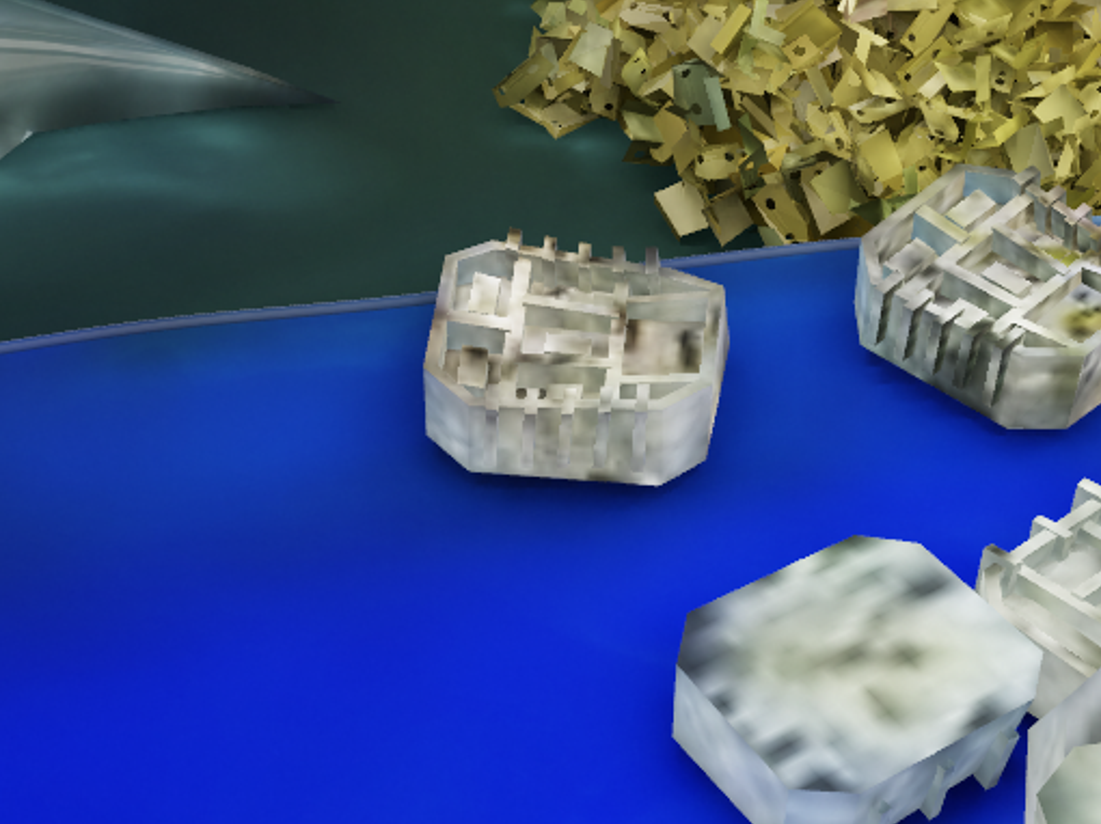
What's the actual width across the whitish octagonal block located at x=769, y=678 (centimeters)?
4.9 cm

What is the depth value of the whitish block located at x=1013, y=264 (centimeters)?
58.5 cm

Guess how far the whitish octagonal block located at x=769, y=678 is from the lens. Measure in centimeters.
50.1 cm

